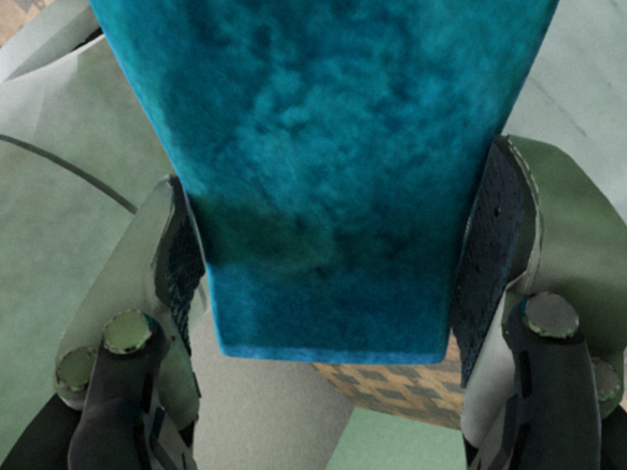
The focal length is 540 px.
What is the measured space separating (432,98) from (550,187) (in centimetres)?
2.5

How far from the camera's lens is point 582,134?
0.30 metres

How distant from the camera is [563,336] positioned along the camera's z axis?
0.251ft

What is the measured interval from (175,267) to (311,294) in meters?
0.04

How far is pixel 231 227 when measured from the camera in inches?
4.76

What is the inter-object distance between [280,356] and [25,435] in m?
0.07

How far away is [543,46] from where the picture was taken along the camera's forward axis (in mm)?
272

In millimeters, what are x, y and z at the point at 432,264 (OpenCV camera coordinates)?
(27, 7, 125)

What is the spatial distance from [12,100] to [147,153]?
0.08m

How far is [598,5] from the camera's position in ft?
0.85

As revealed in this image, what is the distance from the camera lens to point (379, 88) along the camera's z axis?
0.09 metres

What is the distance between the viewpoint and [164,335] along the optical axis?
89mm

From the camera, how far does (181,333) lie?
0.11 meters

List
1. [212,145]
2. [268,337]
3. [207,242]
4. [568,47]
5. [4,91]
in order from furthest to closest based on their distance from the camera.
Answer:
[4,91]
[568,47]
[268,337]
[207,242]
[212,145]

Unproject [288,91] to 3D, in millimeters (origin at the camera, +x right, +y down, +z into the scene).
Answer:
(-4, -25, 95)

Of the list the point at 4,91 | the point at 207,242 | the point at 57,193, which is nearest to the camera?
the point at 207,242

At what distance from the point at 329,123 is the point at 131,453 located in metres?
0.06

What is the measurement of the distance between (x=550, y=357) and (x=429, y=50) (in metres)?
0.05

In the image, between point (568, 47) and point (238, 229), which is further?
point (568, 47)

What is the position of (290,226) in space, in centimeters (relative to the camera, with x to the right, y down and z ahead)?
(-0.5, -0.2, 11.8)

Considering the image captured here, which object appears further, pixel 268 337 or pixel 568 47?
pixel 568 47

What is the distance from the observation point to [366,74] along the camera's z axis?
93mm

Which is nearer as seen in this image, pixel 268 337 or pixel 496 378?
pixel 496 378
